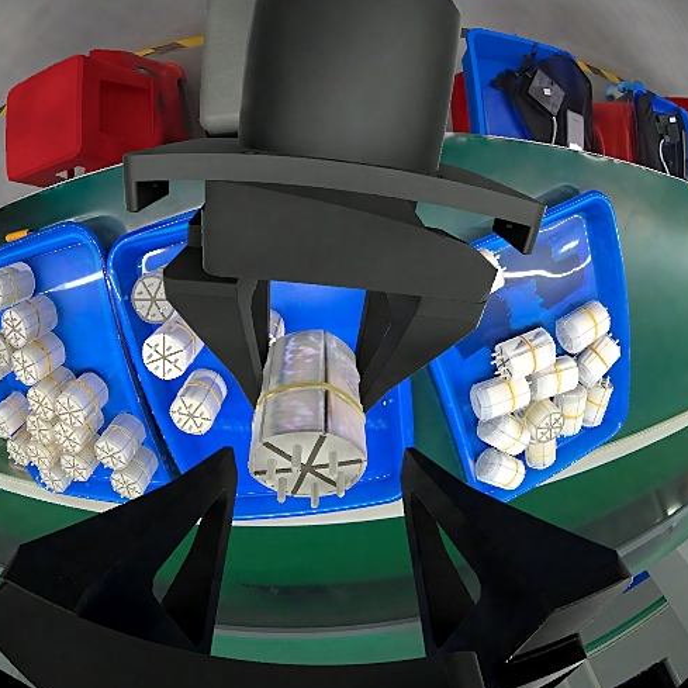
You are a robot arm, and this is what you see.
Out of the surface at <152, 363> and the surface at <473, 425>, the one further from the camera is the surface at <473, 425>.
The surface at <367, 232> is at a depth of 7 cm.
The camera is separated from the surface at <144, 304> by 24 cm.
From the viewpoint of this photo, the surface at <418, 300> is 8 cm away.
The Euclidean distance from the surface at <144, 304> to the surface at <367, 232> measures 23 cm.
